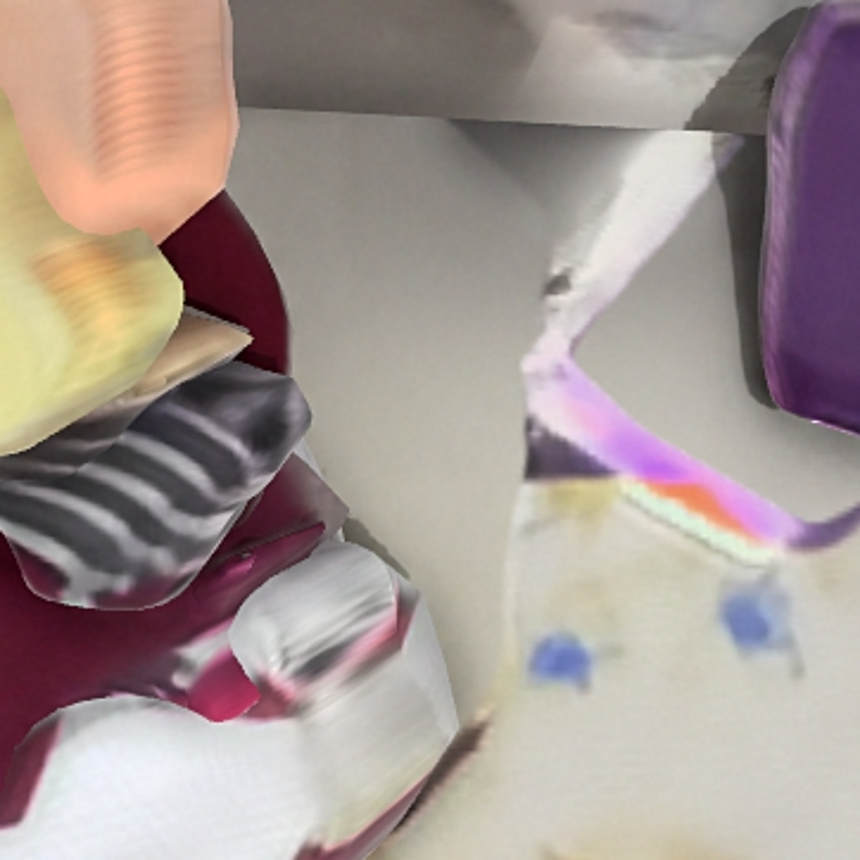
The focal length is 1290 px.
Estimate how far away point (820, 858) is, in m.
0.261
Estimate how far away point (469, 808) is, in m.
0.262
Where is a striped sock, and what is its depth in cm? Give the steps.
Pixel: (108, 540)
Edge pixels: (23, 576), (310, 415)
Size in pixels = √((310 − 23)² + (576 − 415)²) = 329 px
Real size ≈ 5.0 cm
Depth = focal length × real size ÷ size in pixels = 1290 × 5.0 ÷ 329 = 19.6 cm
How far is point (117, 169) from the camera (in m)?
0.169
